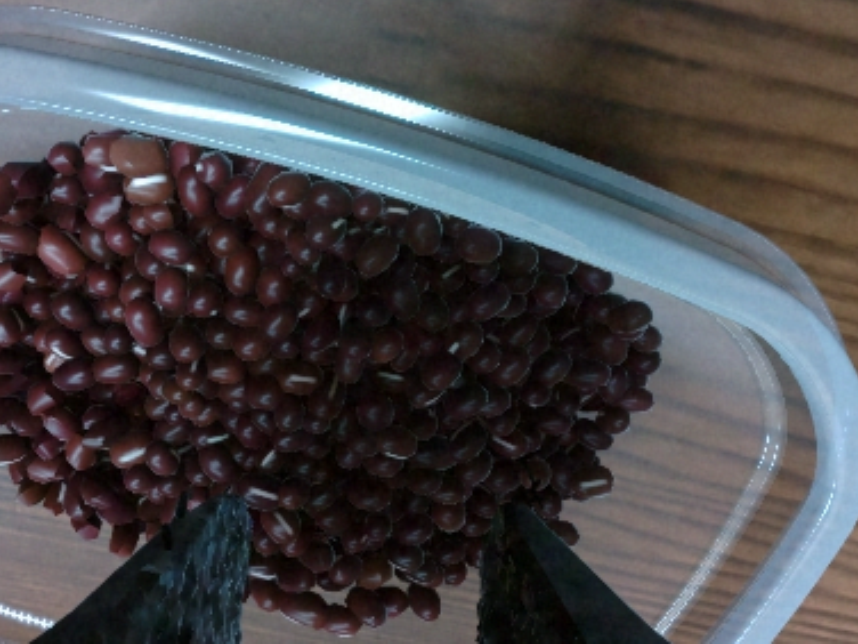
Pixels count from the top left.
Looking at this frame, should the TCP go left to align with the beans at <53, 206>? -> yes
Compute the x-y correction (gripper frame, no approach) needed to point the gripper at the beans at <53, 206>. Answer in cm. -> Go 5.9 centimetres to the left and 3.6 centimetres up.
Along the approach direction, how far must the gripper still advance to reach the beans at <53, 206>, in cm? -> 4.2 centimetres ahead.
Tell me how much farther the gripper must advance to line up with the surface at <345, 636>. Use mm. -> 23 millimetres along the approach axis.
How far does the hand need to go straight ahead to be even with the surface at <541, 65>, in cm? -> About 7.9 centimetres.
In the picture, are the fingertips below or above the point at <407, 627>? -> The fingertips appear above the point at <407, 627> in the picture.
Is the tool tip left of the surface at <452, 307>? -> yes
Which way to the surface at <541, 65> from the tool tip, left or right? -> Right for the surface at <541, 65>.
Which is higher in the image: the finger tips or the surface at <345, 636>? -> In the image, the finger tips appear higher than the surface at <345, 636>.
